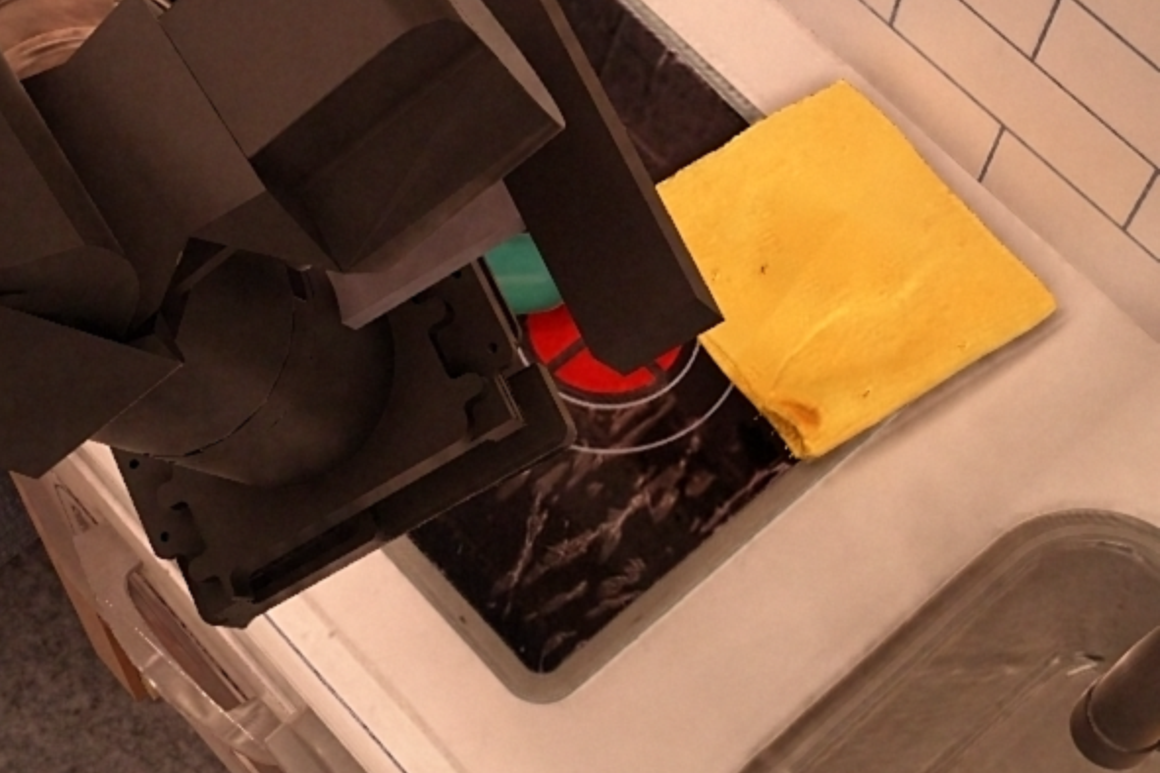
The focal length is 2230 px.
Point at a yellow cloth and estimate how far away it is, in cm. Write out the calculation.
Pixel: (841, 222)
Edge pixels: (754, 123), (923, 394)
Span in the image = √((923 − 754)² + (394 − 123)²) = 319 px
Real span ≈ 10.8 cm
Distance = focal length × real span ÷ span in the image = 2230 × 10.8 ÷ 319 = 75.5 cm
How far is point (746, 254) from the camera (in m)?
0.717
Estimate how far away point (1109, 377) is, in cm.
70.9
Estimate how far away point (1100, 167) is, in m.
0.679
